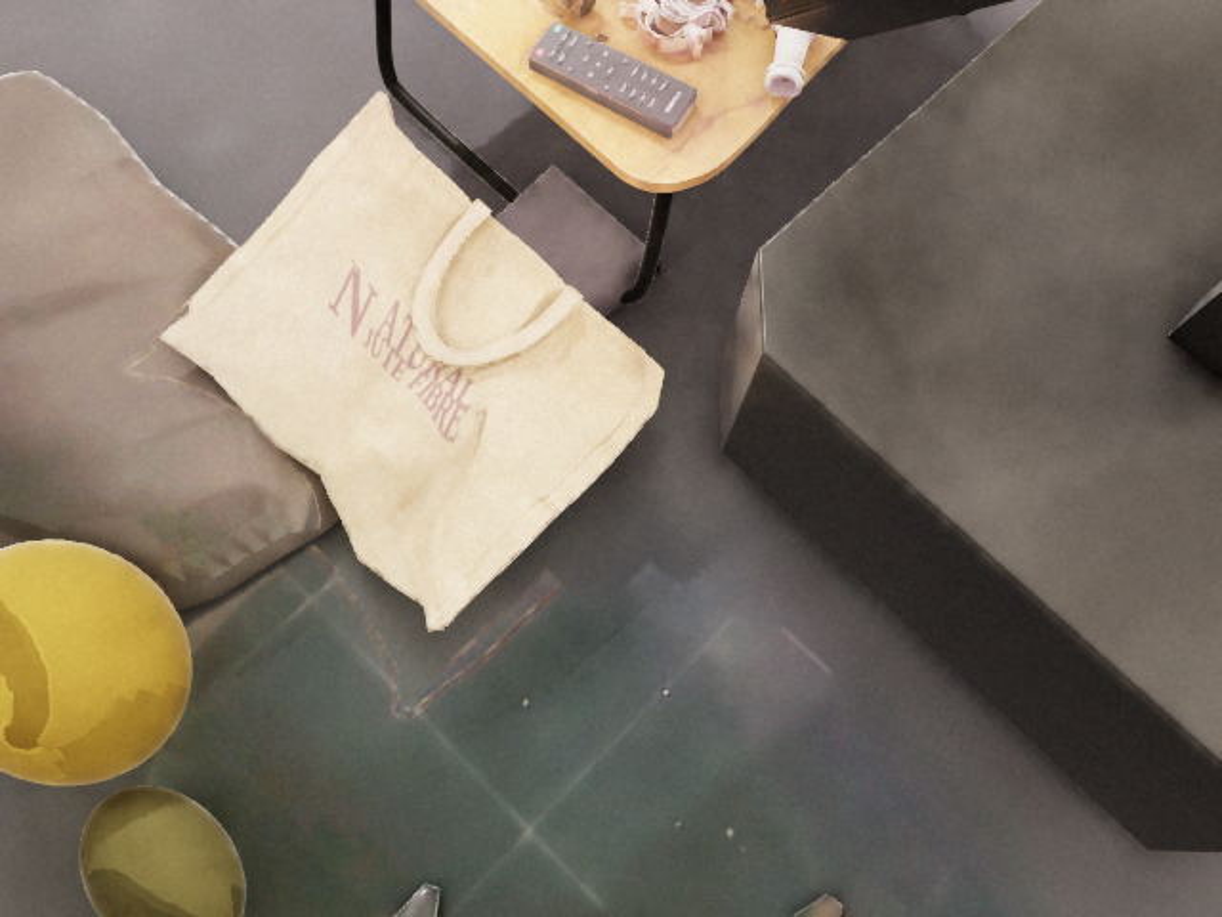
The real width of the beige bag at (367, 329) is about 350 mm.
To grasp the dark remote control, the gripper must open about 47 mm.
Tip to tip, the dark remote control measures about 138 mm.
